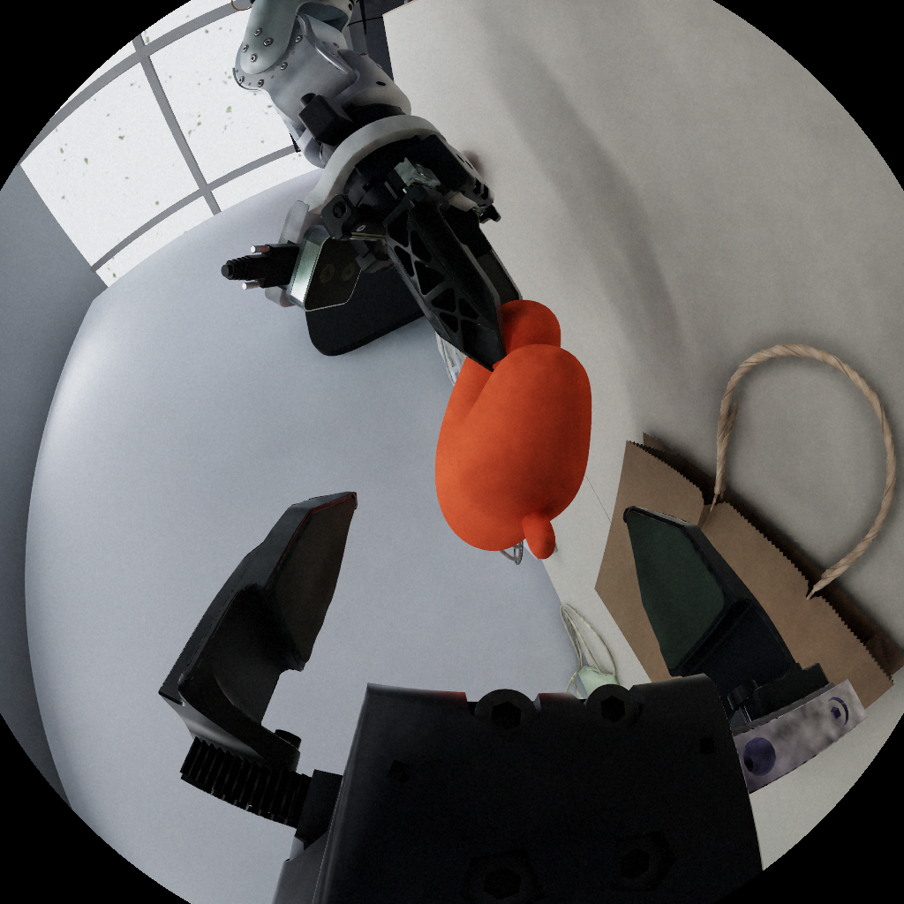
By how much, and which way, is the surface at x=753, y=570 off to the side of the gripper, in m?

0.139 m right

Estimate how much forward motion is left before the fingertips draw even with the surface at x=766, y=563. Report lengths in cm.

0.8 cm

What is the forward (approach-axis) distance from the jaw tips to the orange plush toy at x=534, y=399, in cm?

0.5 cm

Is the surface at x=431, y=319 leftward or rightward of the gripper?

Left

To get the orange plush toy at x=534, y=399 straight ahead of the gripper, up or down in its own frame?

Up

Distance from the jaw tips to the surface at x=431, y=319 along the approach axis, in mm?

53 mm

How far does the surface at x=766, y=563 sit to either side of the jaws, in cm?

14.1 cm right

